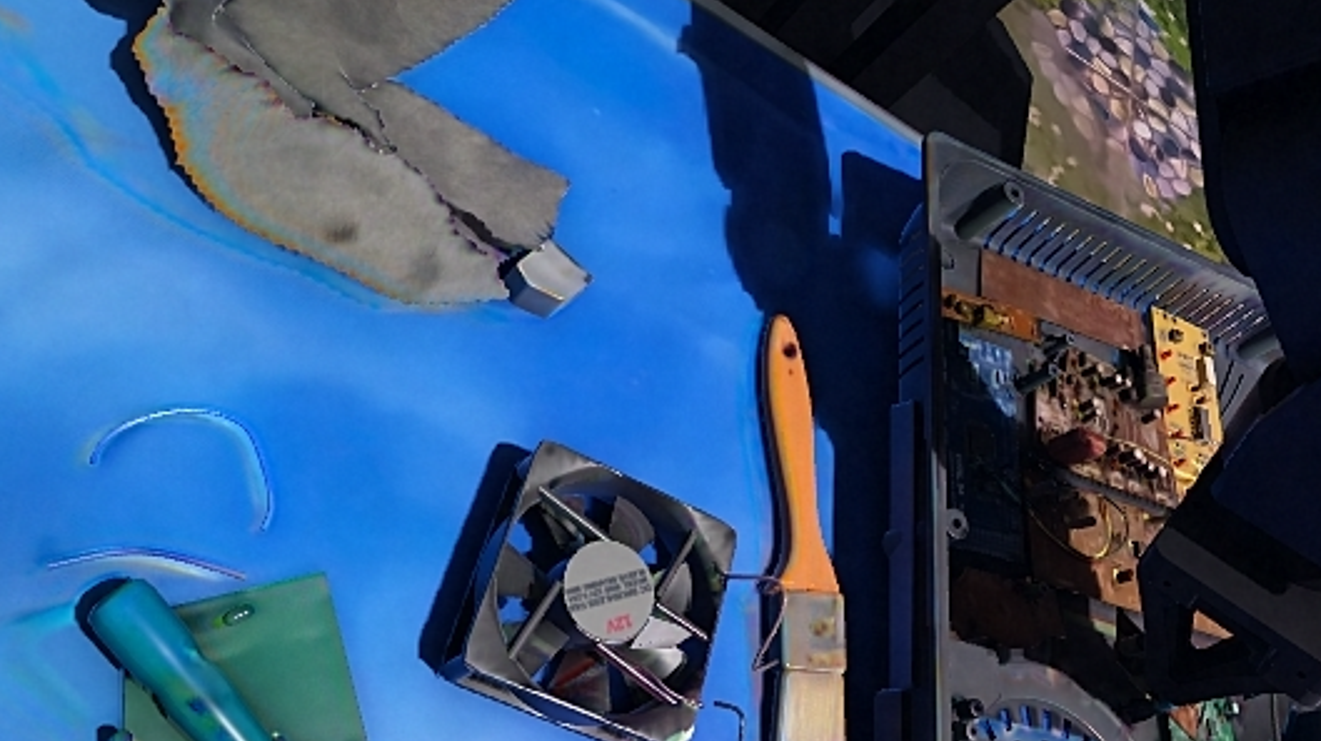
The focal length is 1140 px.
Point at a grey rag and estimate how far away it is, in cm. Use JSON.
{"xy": [288, 140], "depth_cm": 37.9}
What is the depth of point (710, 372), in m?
0.455
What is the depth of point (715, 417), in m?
0.448
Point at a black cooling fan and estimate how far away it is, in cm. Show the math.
Location: (600, 595)
Edge pixels: (578, 733), (672, 496)
Size in pixels = sqrt((672 - 578)**2 + (733 - 496)**2) = 255 px
True size ~ 8.3 cm
Distance from the camera = focal length * true size / size in pixels = 1140 * 8.3 / 255 = 37.1 cm
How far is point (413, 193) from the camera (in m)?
0.398
